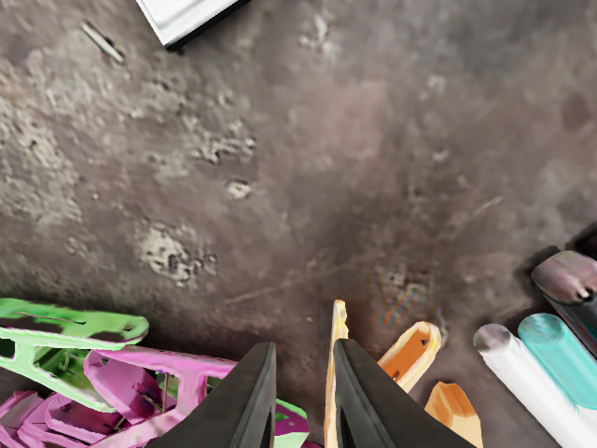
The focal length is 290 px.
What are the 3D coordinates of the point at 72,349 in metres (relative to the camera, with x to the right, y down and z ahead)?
(-0.079, 0.044, 0.099)

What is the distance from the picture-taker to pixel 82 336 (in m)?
0.084

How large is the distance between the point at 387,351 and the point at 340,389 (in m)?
0.042

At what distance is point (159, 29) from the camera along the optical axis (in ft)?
0.221

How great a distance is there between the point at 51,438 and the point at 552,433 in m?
0.164

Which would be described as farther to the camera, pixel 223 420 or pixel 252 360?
pixel 252 360

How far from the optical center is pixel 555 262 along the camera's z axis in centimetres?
8.1

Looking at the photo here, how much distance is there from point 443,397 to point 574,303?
0.047 meters

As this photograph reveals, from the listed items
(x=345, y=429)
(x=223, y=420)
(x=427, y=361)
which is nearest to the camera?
(x=223, y=420)

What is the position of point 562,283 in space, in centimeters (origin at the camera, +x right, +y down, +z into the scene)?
(6.9, 1.6, 7.5)

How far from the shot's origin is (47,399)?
0.336ft

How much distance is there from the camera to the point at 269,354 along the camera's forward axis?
0.064 m

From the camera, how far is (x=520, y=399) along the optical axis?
0.291 ft

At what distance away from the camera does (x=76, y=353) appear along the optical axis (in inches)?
3.93

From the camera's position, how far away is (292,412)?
0.335ft

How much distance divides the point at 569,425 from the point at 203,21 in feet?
0.498

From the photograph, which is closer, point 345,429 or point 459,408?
point 345,429
